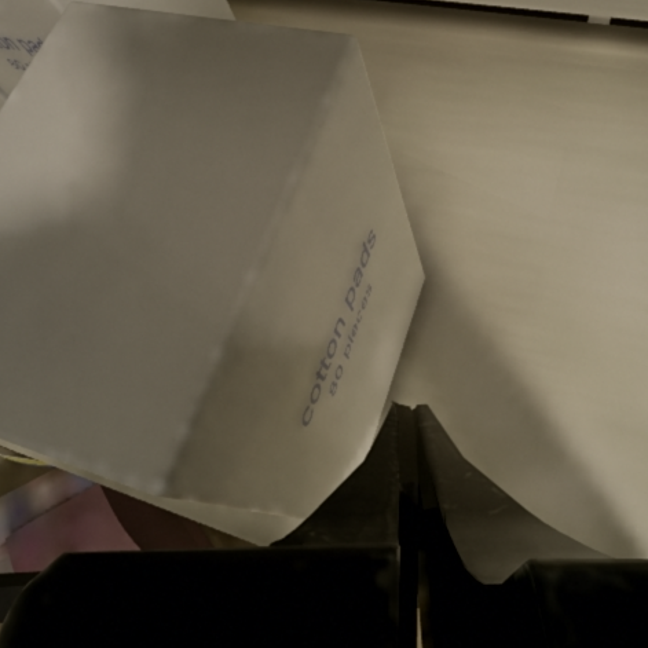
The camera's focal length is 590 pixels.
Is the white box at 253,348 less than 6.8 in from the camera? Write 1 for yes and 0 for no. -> 1
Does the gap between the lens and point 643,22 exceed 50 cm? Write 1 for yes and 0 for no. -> 0
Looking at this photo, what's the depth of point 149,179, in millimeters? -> Maybe 143 mm.
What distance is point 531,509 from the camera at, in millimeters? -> The depth is 226 mm.
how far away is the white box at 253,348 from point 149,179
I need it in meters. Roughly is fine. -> Around 0.05 m.
